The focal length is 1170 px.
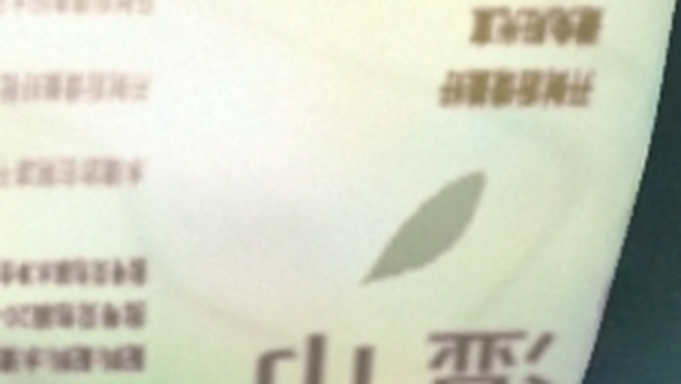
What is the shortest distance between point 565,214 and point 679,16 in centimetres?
5.3

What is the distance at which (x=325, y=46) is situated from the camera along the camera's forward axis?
13.1cm

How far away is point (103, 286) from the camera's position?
0.448 feet

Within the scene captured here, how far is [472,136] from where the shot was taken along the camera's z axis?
5.34 inches

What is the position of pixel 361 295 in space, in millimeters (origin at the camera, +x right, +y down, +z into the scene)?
(2, 12, 139)

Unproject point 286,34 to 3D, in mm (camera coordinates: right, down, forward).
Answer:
(-6, -18, 131)

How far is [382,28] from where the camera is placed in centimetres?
13.1

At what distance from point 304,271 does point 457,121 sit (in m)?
0.03

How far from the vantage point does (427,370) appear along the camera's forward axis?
143mm

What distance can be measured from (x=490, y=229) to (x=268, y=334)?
29mm

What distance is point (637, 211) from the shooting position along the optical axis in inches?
7.32

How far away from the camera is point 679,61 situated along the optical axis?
0.588 feet

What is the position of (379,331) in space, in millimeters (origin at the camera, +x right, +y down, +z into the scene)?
(5, 17, 141)

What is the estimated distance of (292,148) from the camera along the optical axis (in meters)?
0.13

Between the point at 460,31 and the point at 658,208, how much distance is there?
68 millimetres

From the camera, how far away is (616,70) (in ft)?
0.44
